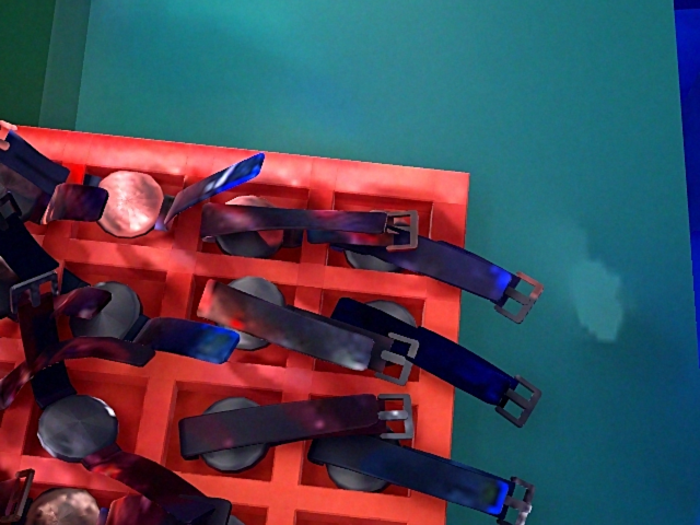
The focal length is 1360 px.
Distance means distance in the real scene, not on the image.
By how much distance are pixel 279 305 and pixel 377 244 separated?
7.2cm

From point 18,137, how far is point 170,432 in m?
0.200

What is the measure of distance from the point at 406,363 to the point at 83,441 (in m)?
0.187

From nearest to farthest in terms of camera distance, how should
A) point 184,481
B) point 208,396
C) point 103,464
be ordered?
1. point 184,481
2. point 103,464
3. point 208,396

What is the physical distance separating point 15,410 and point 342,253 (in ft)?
0.710

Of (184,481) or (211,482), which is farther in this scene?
(211,482)

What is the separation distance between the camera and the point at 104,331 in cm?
79.3

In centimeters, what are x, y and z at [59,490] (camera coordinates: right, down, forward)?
(-16.0, 12.6, 75.2)

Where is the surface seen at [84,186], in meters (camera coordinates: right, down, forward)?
(-0.147, -0.042, 0.755)

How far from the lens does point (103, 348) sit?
0.734 meters

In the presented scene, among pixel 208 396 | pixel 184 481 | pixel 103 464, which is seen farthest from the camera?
pixel 208 396

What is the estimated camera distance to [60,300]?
779 mm

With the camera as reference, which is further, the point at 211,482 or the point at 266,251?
the point at 266,251

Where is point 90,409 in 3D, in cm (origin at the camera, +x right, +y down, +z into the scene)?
(-14.7, 8.3, 77.1)

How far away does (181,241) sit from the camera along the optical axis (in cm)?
82.2

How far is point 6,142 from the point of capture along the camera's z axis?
0.810m

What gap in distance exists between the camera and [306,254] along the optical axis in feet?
2.695

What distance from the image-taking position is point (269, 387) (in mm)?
781

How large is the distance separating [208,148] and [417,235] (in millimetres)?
144

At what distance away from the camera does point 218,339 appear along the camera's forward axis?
0.709 m

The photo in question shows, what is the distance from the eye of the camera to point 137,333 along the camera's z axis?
790mm

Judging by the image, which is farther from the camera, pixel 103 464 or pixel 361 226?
pixel 361 226

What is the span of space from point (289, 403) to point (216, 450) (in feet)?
0.158
